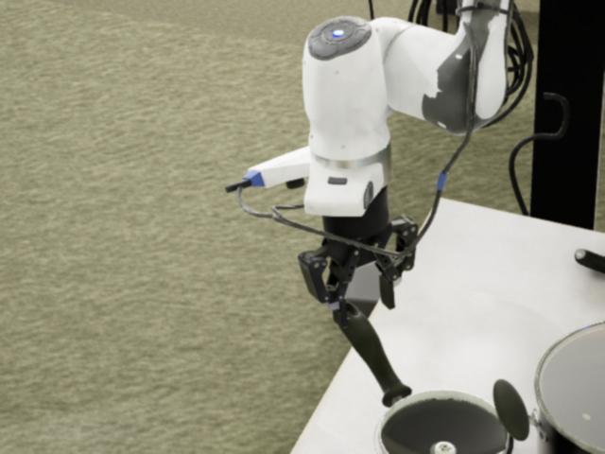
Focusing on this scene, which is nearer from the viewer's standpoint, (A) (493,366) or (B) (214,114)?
(A) (493,366)

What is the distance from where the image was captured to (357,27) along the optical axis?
8.333 ft

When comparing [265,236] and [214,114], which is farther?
[214,114]

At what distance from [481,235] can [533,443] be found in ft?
1.270

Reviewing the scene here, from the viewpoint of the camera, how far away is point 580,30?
3.169m

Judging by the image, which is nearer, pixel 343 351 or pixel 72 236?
pixel 343 351

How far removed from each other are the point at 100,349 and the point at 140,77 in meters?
0.719

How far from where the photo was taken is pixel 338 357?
354.6cm

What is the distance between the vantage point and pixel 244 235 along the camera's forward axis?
3.783 metres

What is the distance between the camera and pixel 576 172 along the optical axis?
330.7cm

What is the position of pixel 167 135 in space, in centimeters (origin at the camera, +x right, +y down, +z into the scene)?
(-22.3, -15.1, 400.3)

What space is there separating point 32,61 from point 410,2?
2.237 feet

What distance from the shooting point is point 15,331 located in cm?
360.9

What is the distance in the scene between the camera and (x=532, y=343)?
2.868 m

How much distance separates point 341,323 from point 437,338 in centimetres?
21.3

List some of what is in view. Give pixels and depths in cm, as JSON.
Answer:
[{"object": "small black saucepan", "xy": [372, 353], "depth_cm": 272.0}, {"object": "big black spoon", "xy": [586, 261], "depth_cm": 296.3}]

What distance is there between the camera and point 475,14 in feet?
8.341

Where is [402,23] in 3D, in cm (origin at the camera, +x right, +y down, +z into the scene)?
(10.8, -22.0, 261.6)
